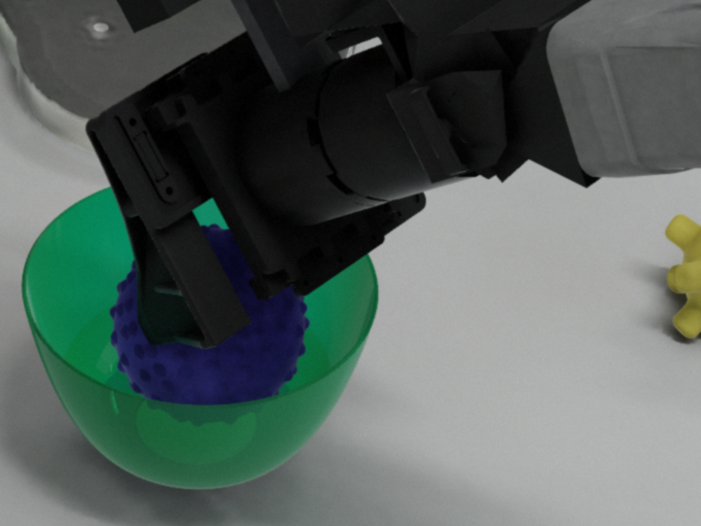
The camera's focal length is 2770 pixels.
### Between the point at x=406, y=259 and the point at x=180, y=112, which is further from where the shot was taken?
The point at x=406, y=259

### depth from camera for the point at x=151, y=520
117.7 cm

### From the camera's point of view, is the point at x=268, y=500 more than 280 cm away? Return a boolean.
False

### Looking at this photo, what's the depth of the point at x=441, y=459?
121.7 cm

### More than 220 cm between the camera and the point at x=76, y=495? Return a boolean.
False

### Compute the norm of the vector from the point at x=441, y=459 to the point at x=76, y=495.
16.1 cm

